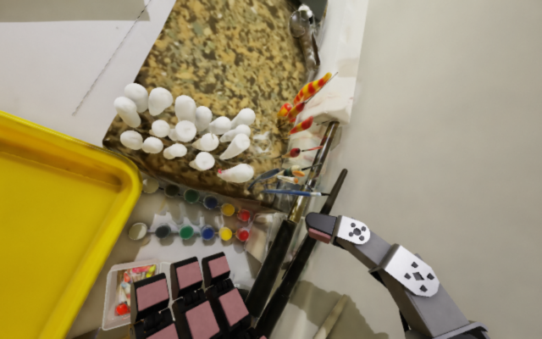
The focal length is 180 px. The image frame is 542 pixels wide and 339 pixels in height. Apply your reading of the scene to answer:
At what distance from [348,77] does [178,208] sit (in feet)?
1.202

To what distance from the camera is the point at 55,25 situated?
212mm

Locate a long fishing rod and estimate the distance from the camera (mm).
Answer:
[301, 255], 269 mm

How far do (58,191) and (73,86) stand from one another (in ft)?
0.419

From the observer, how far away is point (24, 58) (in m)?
0.198

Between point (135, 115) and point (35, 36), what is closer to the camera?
point (135, 115)

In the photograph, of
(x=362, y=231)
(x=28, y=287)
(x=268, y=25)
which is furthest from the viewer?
(x=268, y=25)

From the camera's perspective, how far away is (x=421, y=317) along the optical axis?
116mm

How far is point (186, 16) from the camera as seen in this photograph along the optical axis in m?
0.240

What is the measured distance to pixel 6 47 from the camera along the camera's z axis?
19.2 cm

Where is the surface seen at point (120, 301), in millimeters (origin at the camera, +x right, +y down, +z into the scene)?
(-189, 166, 225)

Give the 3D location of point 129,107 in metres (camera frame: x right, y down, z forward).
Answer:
(-0.121, -0.053, 0.153)

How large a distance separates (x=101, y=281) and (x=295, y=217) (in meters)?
0.260

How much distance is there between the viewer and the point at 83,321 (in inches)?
8.31

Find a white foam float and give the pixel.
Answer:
(206, 113)

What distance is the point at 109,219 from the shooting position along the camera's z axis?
0.694 ft

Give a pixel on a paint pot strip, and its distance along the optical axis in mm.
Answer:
[169, 191], 249 mm

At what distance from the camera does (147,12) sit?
0.854 ft

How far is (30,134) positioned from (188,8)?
23.0cm

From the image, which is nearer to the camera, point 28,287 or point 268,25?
point 28,287
